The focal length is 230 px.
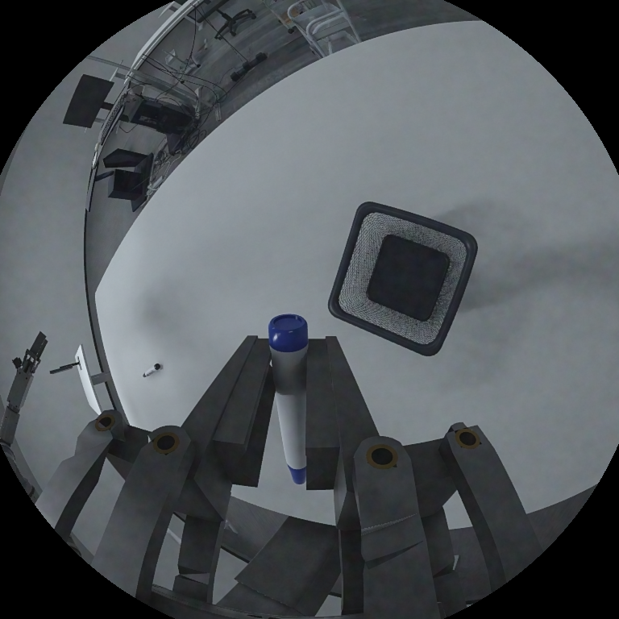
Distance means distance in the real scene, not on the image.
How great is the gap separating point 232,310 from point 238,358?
0.259 meters

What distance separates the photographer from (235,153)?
28.8cm

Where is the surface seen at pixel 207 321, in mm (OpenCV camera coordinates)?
(-165, 20, 352)

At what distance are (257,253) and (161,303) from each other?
0.935 feet

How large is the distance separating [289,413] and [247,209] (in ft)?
0.905

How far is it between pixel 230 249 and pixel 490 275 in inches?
12.57

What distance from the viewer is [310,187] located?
24.4 centimetres

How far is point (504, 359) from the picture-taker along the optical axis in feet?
0.567

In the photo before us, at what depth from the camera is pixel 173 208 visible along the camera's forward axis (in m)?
0.372

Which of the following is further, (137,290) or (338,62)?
(137,290)

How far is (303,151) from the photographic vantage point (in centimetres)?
24.1

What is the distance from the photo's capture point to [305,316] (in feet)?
0.883

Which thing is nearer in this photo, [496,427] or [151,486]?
[151,486]

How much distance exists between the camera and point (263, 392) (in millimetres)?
82

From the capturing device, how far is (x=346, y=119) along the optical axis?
21.0 centimetres

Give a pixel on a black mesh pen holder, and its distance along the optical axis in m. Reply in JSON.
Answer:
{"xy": [405, 270], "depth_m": 0.209}

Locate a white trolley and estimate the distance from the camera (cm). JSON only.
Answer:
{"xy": [325, 50], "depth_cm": 81.8}

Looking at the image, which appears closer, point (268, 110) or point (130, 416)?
point (268, 110)

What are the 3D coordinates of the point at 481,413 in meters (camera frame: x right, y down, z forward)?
(0.187, 0.113, 0.187)
